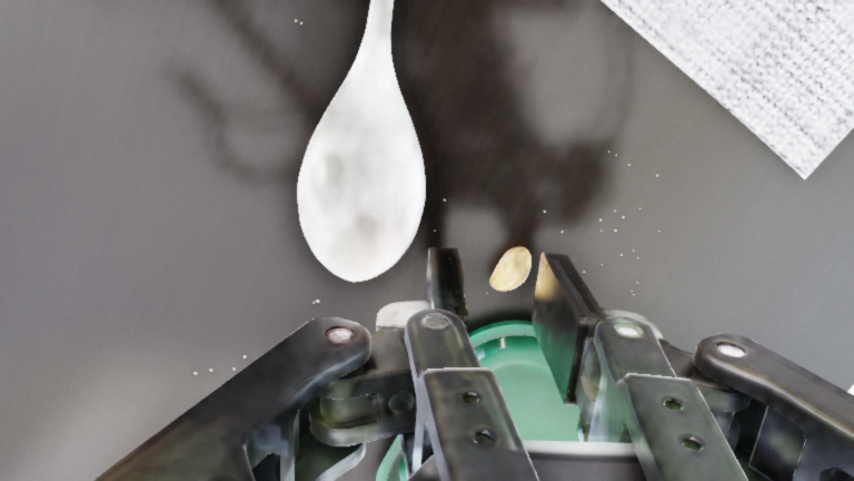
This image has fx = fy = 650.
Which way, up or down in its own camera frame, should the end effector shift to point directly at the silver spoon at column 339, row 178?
up
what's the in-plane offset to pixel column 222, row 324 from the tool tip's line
left by 8.0 centimetres; down by 2.2 centimetres
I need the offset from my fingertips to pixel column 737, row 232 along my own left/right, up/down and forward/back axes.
right by 7.4 centimetres; up by 0.7 centimetres; forward by 1.8 centimetres
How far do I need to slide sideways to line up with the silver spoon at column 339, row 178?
left by 4.1 centimetres
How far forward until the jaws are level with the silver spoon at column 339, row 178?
approx. 1.6 centimetres
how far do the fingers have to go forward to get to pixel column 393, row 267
approx. 2.0 centimetres
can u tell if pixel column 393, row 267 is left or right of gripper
left
